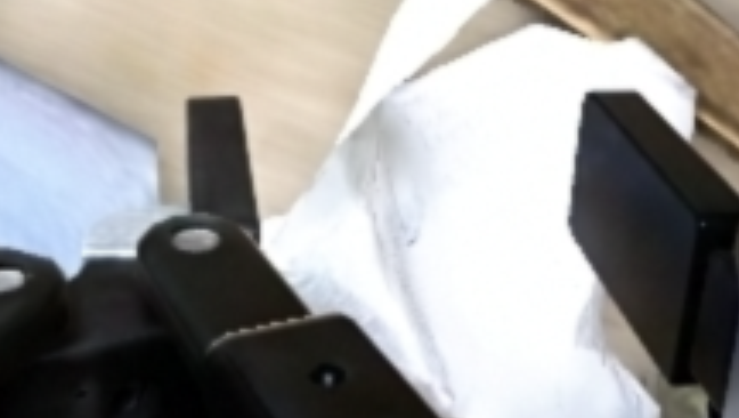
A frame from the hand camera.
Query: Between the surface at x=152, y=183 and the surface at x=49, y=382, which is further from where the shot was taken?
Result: The surface at x=152, y=183.
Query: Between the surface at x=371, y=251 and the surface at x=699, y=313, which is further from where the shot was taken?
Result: The surface at x=371, y=251.
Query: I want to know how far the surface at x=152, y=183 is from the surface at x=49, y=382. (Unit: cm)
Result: 18.9 centimetres.
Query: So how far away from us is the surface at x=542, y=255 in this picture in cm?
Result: 31.2 centimetres.
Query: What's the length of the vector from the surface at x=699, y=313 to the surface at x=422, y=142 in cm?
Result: 18.4 centimetres.
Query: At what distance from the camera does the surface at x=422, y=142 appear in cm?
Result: 32.4 centimetres.
